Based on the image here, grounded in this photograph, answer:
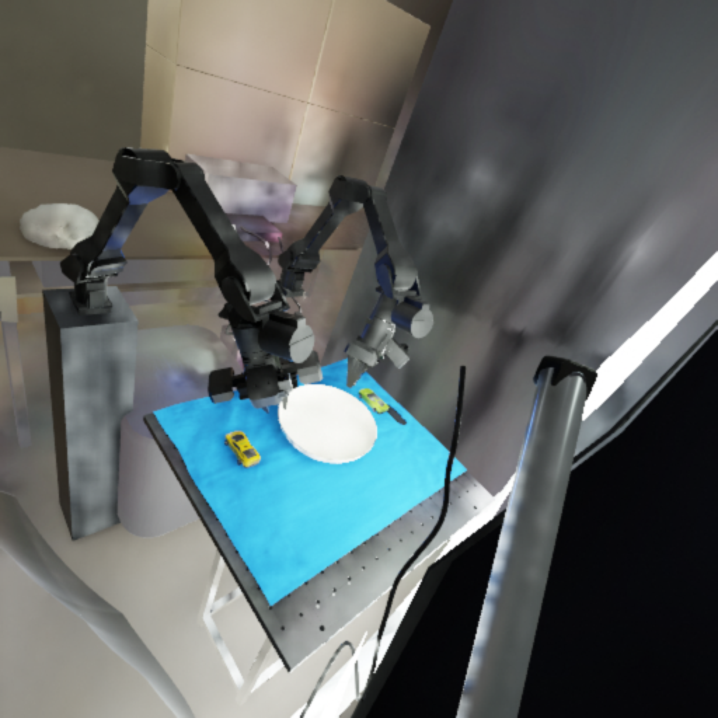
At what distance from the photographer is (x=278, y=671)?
1.104 meters

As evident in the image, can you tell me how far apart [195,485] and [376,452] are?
33.7cm

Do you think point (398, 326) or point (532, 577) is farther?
point (398, 326)

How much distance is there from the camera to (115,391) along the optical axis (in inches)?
39.24

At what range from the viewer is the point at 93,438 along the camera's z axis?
1.041m

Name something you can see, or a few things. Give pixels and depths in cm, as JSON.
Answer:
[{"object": "yellow toy car", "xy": [251, 457], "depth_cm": 70.8}, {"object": "plate", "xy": [337, 424], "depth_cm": 86.1}]

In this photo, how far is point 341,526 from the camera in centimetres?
68.4

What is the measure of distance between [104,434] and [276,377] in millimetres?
647

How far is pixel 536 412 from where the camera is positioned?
267 mm

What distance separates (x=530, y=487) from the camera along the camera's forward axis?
247mm

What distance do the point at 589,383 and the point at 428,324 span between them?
0.557 meters

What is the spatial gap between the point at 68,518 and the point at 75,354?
620mm

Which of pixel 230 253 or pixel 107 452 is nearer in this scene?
pixel 230 253

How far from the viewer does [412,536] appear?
717 millimetres

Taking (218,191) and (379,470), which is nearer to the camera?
(379,470)

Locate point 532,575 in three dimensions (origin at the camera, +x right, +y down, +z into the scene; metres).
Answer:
(0.092, 0.116, 0.230)

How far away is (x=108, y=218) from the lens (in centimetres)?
73.6

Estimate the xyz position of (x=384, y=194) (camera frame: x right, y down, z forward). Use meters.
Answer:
(0.054, -0.343, 0.899)
